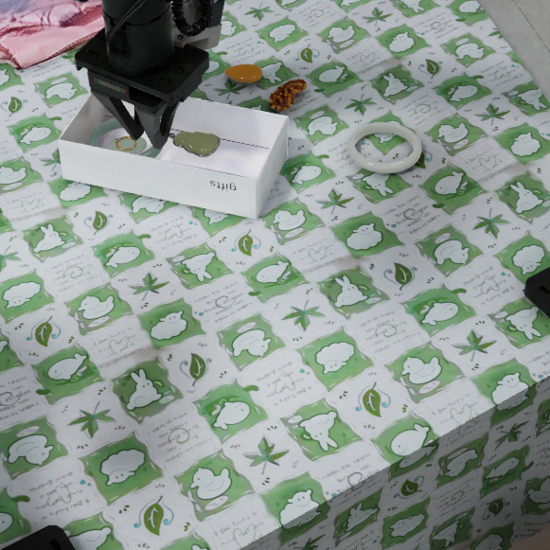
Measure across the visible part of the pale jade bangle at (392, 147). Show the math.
Actual size ≈ 6.9 cm
Edges: (347, 147), (421, 147)
Size in pixels = 421 - 347 = 74 px
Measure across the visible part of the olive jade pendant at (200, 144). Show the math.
Actual size ≈ 4.4 cm
Edges: (172, 140), (218, 147)
Size in pixels = sqrt((218 - 172)^2 + (147 - 140)^2) = 47 px
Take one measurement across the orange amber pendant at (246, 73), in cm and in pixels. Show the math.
Actual size ≈ 3.7 cm
Edges: (225, 73), (261, 73)
Size in pixels = 261 - 225 = 36 px
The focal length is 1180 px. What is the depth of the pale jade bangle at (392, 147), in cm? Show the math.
Distance from the camera = focal length * actual size / size in pixels = 1180 * 6.9 / 74 = 110.0 cm
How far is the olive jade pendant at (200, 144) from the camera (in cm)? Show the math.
Distance from the camera = focal length * actual size / size in pixels = 1180 * 4.4 / 47 = 110.5 cm
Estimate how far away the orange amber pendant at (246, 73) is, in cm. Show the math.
Distance from the camera = focal length * actual size / size in pixels = 1180 * 3.7 / 36 = 121.3 cm
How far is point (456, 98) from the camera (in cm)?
117.7
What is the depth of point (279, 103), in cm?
115.8
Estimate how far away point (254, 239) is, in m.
1.04
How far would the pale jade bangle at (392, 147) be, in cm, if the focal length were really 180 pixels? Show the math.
Distance from the camera = focal length * actual size / size in pixels = 180 * 6.9 / 74 = 16.8 cm
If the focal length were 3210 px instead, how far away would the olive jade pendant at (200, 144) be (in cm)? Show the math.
Distance from the camera = focal length * actual size / size in pixels = 3210 * 4.4 / 47 = 300.5 cm
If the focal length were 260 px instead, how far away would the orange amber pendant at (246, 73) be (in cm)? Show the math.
Distance from the camera = focal length * actual size / size in pixels = 260 * 3.7 / 36 = 26.7 cm
